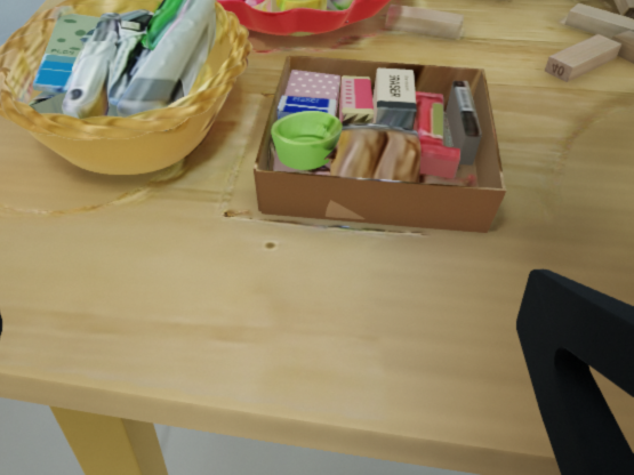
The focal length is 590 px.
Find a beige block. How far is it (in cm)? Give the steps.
Location: (404, 16)
Edges: (386, 15), (462, 26)
Apparent size = sqrt((462 - 386)^2 + (26 - 15)^2) = 77 px
Physical size ≈ 6.6 cm
Distance from the camera = focal length * physical size / apparent size = 590 * 6.6 / 77 = 50.6 cm
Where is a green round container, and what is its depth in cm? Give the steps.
Location: (317, 128)
Edges: (275, 148), (341, 131)
Apparent size = sqrt((341 - 275)^2 + (148 - 131)^2) = 68 px
Physical size ≈ 4.2 cm
Distance from the camera = focal length * physical size / apparent size = 590 * 4.2 / 68 = 36.4 cm
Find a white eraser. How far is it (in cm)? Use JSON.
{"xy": [392, 91], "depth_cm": 39.6}
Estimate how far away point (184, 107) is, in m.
0.334
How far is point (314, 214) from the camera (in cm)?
35.2
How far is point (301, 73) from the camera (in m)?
0.426
